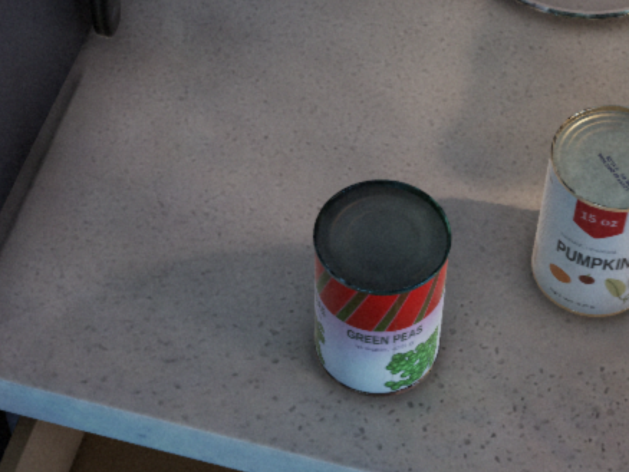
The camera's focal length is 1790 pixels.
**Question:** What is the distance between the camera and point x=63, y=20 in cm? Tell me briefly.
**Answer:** The camera's distance to point x=63, y=20 comes out to 115.0 centimetres.

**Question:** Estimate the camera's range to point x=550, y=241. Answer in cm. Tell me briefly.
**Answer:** From the lens, point x=550, y=241 is about 104.2 centimetres away.

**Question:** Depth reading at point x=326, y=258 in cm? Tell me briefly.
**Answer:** Measured from the camera, point x=326, y=258 is 96.8 centimetres away.

